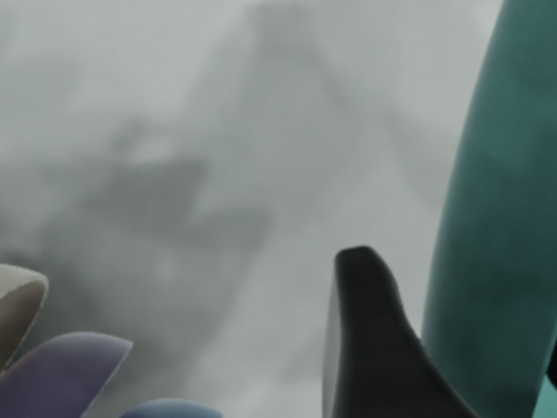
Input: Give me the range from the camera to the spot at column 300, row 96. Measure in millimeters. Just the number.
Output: 353
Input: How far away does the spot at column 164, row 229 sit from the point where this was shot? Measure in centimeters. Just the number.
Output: 33.4
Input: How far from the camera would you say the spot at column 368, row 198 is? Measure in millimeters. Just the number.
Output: 357
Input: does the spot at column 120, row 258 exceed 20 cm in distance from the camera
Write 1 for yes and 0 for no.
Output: 1
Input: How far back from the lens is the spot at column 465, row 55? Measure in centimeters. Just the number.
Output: 37.4
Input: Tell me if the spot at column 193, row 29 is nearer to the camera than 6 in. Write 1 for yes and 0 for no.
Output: 0
